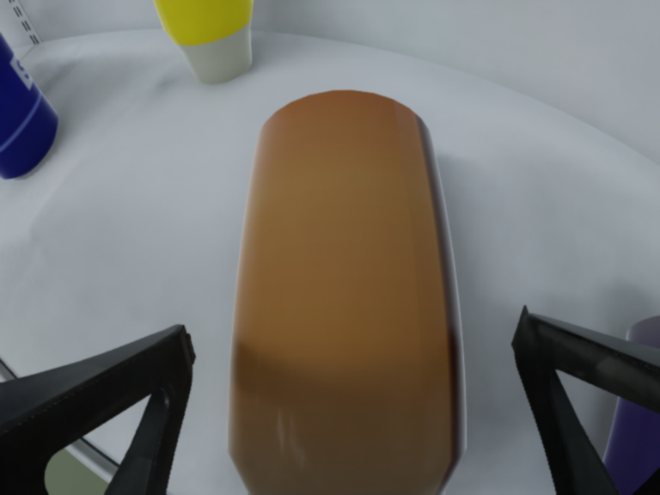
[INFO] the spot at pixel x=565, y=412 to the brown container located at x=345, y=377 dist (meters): 0.060
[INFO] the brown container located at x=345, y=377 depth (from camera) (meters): 0.060
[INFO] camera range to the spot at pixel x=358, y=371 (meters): 0.060
